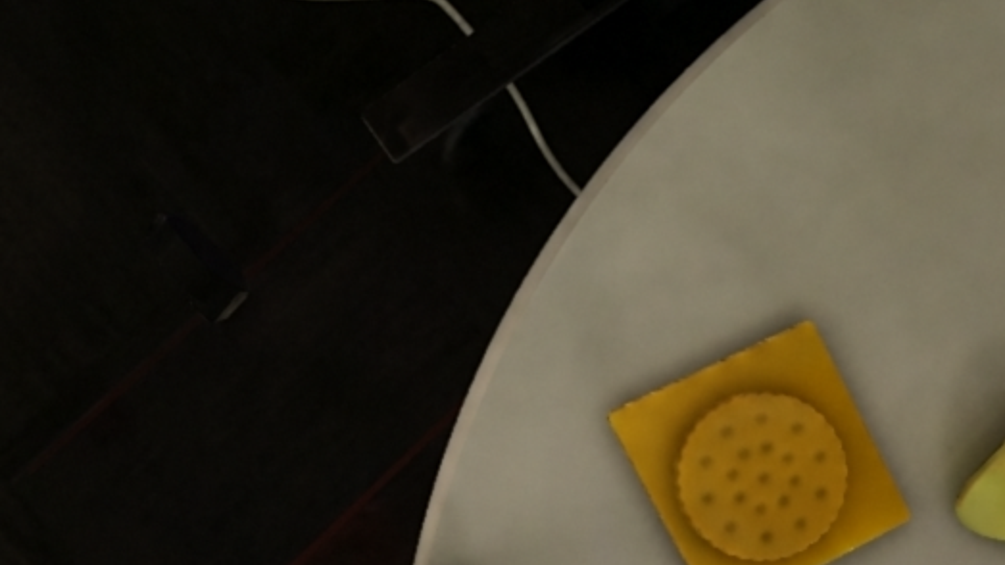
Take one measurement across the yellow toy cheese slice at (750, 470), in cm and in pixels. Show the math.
True span ≈ 6.3 cm
Edges: (660, 516), (860, 415)
Span in pixels = √((860 - 660)² + (516 - 415)²) = 224 px
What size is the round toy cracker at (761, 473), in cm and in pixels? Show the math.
True span ≈ 4.8 cm
Edges: (699, 535), (820, 415)
Span in pixels = √((820 - 699)² + (535 - 415)²) = 170 px
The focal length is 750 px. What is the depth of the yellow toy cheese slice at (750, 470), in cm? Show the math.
Depth = focal length × true span / span in pixels = 750 × 6.3 / 224 = 21.1 cm
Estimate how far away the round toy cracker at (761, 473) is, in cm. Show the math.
Depth = focal length × true span / span in pixels = 750 × 4.8 / 170 = 21.2 cm
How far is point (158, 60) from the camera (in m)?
0.957
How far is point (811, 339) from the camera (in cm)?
21.2
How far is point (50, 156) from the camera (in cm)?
95.7
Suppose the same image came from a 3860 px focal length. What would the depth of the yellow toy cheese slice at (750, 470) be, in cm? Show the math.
Depth = focal length × true span / span in pixels = 3860 × 6.3 / 224 = 108.6 cm
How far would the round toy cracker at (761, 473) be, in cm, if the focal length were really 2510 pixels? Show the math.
Depth = focal length × true span / span in pixels = 2510 × 4.8 / 170 = 70.9 cm
